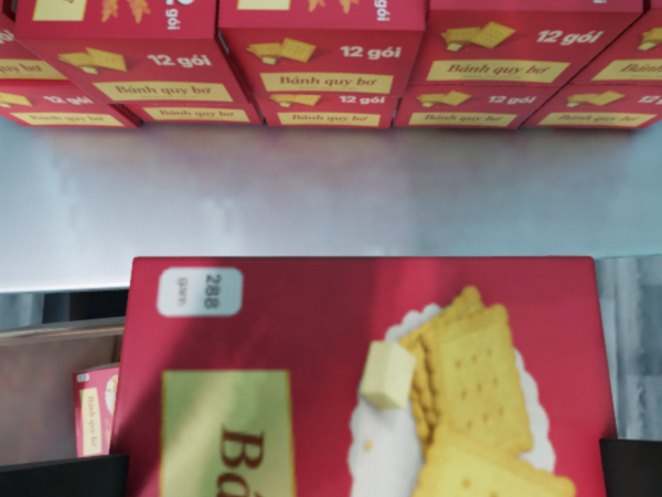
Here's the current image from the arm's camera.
Range to the point at column 13, row 60 (cm)? Just the number.
=> 21
What's the depth of the point at column 648, row 323 in this frame (cm)? Just the number.
=> 105
Does the gap between the lens and the point at column 626, row 329 exceed 50 cm?
=> yes
Let me know the depth of the point at column 503, row 154. In cm, please. Just the number.
=> 28
Is it the case that the point at column 642, row 49 lies farther from the camera than the point at column 147, row 374?
=> yes
Please report the distance between the lens and the point at column 150, row 390. In cm, please. Just the number.
=> 7
How far apart are the point at column 642, row 49 and the point at column 503, row 154 in real space, point to point (cm)? Just the number.
=> 10
